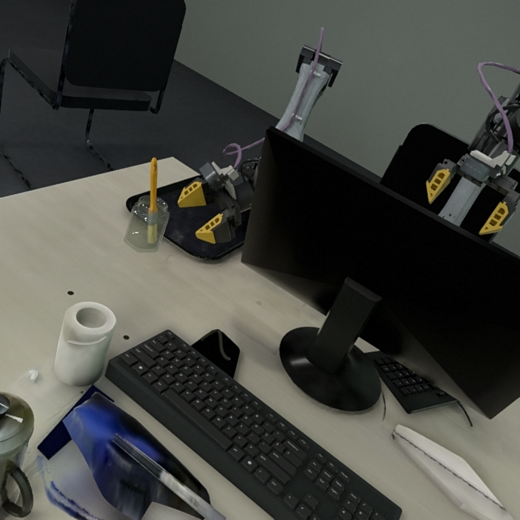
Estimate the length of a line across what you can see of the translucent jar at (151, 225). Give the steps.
Actual span: about 7.0 cm
Opposite edges: (129, 219), (165, 230)
Apparent span = sqrt((165 - 129)^2 + (230 - 219)^2) = 38 px
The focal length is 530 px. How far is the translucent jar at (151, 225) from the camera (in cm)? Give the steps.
Depth = focal length * actual span / apparent span = 530 * 7.0 / 38 = 97.6 cm
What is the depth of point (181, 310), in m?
0.94
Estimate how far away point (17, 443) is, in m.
0.50
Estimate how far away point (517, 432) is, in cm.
100.5
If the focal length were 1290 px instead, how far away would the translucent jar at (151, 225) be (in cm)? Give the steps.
Depth = focal length * actual span / apparent span = 1290 * 7.0 / 38 = 237.6 cm
